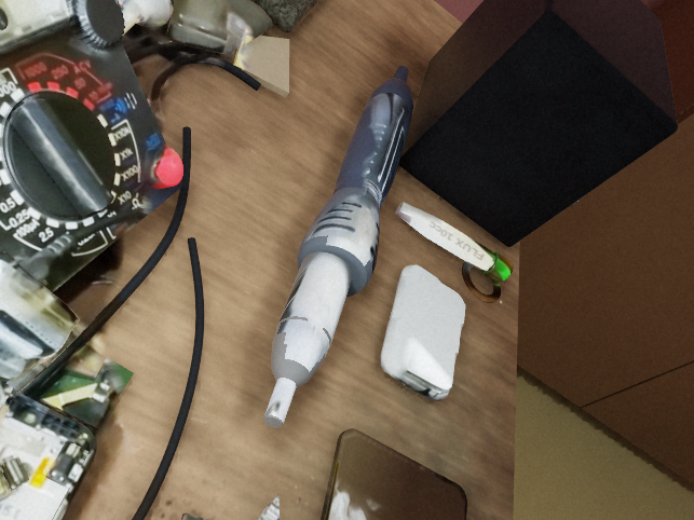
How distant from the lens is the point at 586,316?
1.364m

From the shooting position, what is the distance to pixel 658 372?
1.429 meters

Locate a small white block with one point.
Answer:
[417,361]

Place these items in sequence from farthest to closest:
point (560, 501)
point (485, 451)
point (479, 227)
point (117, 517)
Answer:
1. point (560, 501)
2. point (479, 227)
3. point (485, 451)
4. point (117, 517)

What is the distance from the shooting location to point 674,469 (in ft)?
5.449

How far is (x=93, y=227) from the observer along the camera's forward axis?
0.729 ft

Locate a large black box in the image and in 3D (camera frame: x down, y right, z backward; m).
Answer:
(499, 127), at (-0.072, 0.083, -0.362)

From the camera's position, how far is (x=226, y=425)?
0.243 meters

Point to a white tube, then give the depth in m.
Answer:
(418, 217), 0.367 m

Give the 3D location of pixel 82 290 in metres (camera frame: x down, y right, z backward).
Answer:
(0.012, -0.100, -0.239)

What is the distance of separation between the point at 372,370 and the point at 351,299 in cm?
3.8

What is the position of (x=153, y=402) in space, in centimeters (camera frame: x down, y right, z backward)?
(5.3, -7.2, -23.1)

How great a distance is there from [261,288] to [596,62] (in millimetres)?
197

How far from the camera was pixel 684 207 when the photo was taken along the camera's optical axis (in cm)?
113.8

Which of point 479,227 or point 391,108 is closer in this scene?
point 391,108

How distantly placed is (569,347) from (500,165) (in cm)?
116.6

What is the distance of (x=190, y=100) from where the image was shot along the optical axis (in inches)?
12.80

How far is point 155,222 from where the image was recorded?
27.4 cm

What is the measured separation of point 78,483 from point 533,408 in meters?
1.486
